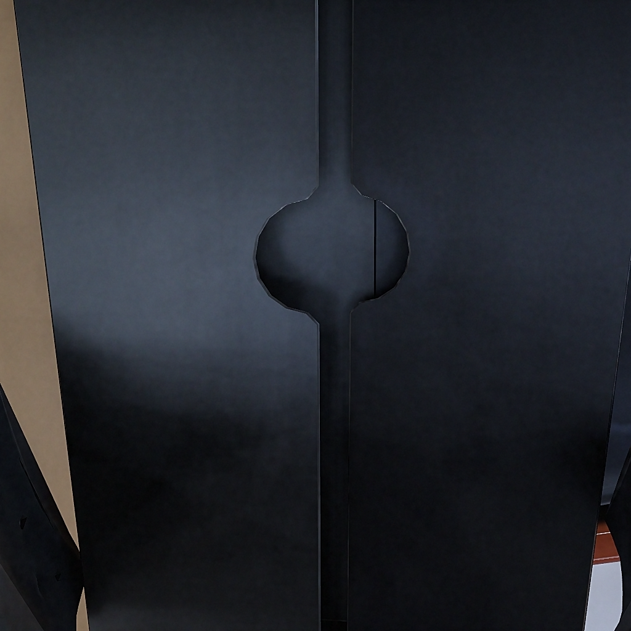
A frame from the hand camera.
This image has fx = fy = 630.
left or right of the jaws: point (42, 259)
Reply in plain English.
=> To grasp point (42, 259), the jaws have to slide left.
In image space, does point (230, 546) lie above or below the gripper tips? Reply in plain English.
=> In the picture, point (230, 546) is below the gripper tips.
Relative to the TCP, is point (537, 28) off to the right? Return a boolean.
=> true
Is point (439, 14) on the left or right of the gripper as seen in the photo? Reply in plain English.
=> To bring the tool in line with point (439, 14), nudge it right.
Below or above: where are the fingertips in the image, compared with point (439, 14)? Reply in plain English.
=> The fingertips appear below point (439, 14) in the image.
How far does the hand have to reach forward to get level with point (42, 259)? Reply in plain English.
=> In the pointing direction, the distance still to close between the jaws and point (42, 259) is 5.0 cm.
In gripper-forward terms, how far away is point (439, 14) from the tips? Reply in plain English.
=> Looking down the gripper's axis, the fingertips are behind point (439, 14) by 1.3 cm.
